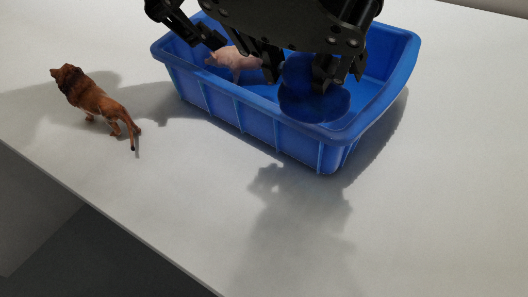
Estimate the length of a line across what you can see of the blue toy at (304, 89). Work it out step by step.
Physical size ≈ 5.4 cm
Edges: (280, 62), (333, 121)
Size in the image = √((333 − 280)² + (121 − 62)²) = 79 px
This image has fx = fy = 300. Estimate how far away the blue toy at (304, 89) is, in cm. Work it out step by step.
Depth = focal length × physical size ÷ size in the image = 300 × 5.4 ÷ 79 = 20.5 cm
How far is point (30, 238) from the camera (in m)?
1.007
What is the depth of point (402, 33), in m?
0.324
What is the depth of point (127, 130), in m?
0.356
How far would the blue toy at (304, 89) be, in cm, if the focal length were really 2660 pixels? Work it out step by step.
Depth = focal length × physical size ÷ size in the image = 2660 × 5.4 ÷ 79 = 181.8 cm
